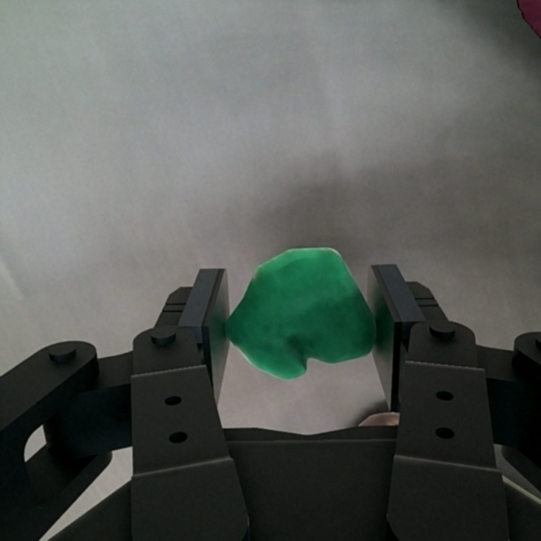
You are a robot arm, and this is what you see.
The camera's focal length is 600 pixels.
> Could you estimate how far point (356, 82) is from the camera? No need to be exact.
7 inches
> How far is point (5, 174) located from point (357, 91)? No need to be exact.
5 inches
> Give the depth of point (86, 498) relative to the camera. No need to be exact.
10 inches
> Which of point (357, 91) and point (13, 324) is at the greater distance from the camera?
Point (13, 324)
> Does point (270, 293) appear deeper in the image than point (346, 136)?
No
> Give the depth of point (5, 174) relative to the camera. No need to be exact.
8 inches
